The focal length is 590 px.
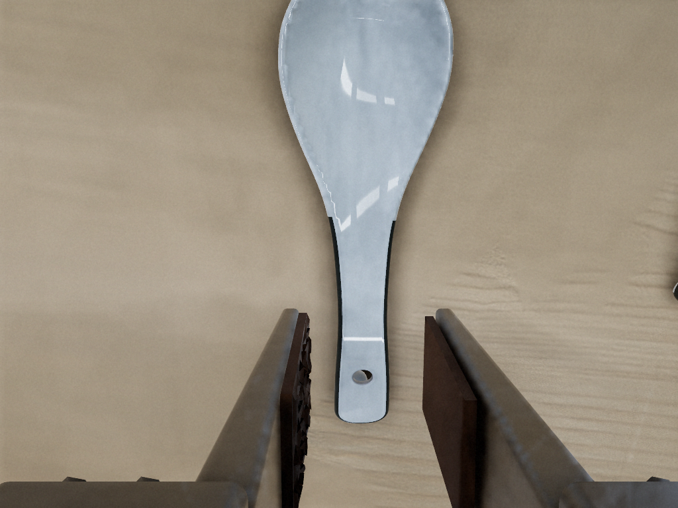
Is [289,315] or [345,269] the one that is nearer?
[289,315]

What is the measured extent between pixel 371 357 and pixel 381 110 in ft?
0.234

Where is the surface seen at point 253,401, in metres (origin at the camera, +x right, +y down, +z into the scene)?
(-0.013, 0.023, 0.093)

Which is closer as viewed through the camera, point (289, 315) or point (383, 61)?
point (289, 315)

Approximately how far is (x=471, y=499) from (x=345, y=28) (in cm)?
12.0

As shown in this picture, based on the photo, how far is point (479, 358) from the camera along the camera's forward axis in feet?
0.363

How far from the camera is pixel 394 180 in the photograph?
0.165 metres

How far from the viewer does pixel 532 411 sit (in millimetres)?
90

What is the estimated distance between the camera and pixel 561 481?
0.234ft

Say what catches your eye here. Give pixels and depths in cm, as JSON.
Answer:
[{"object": "white soup spoon", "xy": [349, 81], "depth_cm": 16.4}]

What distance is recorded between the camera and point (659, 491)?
6.1cm

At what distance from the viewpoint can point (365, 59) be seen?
163 millimetres

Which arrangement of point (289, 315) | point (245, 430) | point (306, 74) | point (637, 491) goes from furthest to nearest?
point (306, 74) → point (289, 315) → point (245, 430) → point (637, 491)

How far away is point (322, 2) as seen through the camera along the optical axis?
0.149m

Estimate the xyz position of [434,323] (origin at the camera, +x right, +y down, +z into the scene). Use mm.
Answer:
(22, 16, 136)

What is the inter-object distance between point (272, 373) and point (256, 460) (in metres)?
0.028

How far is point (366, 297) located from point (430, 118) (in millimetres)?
53

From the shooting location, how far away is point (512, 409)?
0.295 feet
